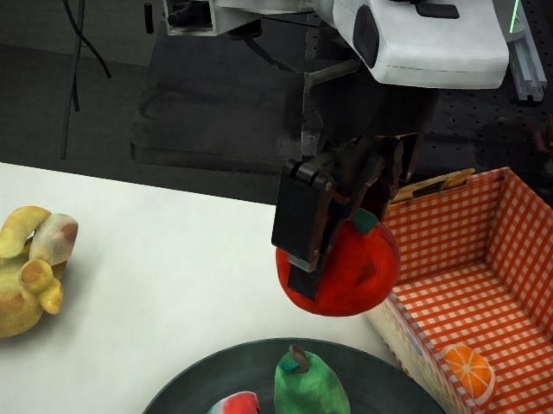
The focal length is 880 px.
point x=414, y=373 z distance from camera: 71 centimetres
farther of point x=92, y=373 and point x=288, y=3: point x=92, y=373
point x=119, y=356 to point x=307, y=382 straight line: 19 centimetres
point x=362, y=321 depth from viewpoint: 77 centimetres
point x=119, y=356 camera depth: 73 centimetres
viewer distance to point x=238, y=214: 87 centimetres
